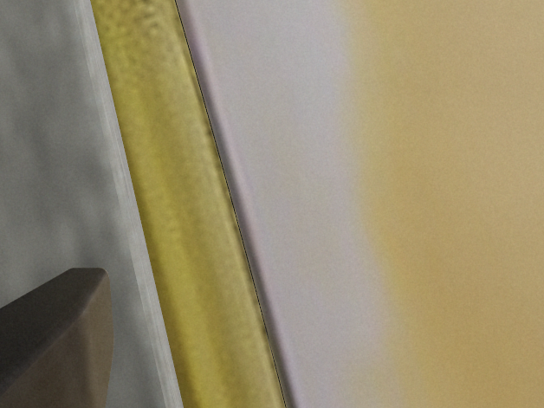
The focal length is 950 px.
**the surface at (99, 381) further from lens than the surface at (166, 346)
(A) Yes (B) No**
B

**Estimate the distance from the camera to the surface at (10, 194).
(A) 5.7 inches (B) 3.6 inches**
A

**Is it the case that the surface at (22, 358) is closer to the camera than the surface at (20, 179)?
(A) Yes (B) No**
A

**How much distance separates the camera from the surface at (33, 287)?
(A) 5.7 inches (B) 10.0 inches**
A

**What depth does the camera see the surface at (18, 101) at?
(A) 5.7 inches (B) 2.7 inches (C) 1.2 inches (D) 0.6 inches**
A

